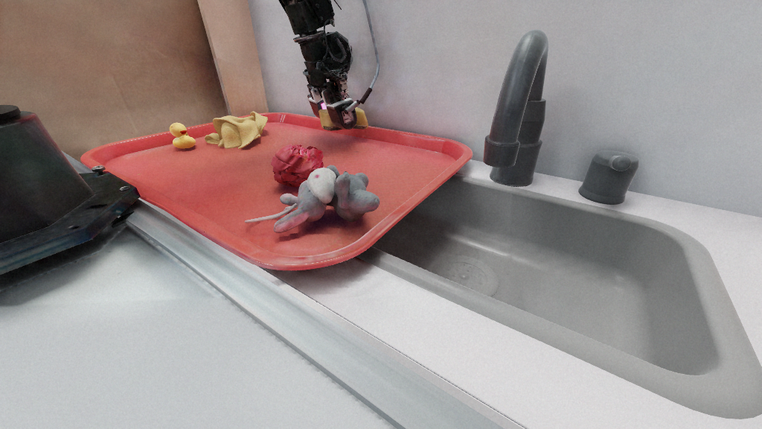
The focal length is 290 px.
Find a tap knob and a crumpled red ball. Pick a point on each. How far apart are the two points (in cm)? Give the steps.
Tap knob: at (603, 177), depth ≈ 26.8 cm
Crumpled red ball: at (291, 167), depth ≈ 27.4 cm
Difference in the image plane ≈ 29.0 cm
Depth difference = 27.4 − 26.8 = 0.6 cm
Distance = √(difference in the image plane² + depth difference²) = √(29.0² + 0.6²) = 29.0 cm
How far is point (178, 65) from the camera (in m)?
0.461
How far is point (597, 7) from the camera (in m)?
0.260
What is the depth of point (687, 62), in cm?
24.4
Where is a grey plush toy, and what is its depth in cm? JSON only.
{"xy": [323, 181], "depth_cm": 21.4}
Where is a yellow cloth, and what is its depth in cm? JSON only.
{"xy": [244, 127], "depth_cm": 40.9}
